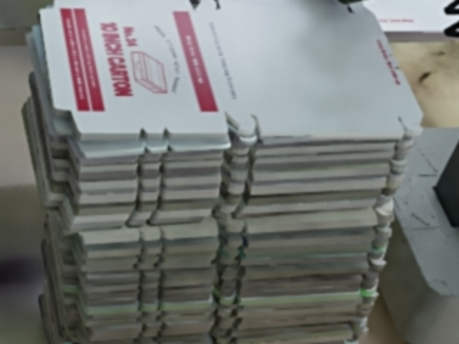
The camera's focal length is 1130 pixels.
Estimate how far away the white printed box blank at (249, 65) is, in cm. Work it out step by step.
Actual span ≈ 61.8 cm
Opposite edges: (46, 65), (398, 65)
Apparent span = 398 - 46 = 352 px
Depth = focal length · actual span / apparent span = 1130 · 61.8 / 352 = 198.4 cm
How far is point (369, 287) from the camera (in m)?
2.16
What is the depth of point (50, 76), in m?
1.81
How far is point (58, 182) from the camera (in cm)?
186.9
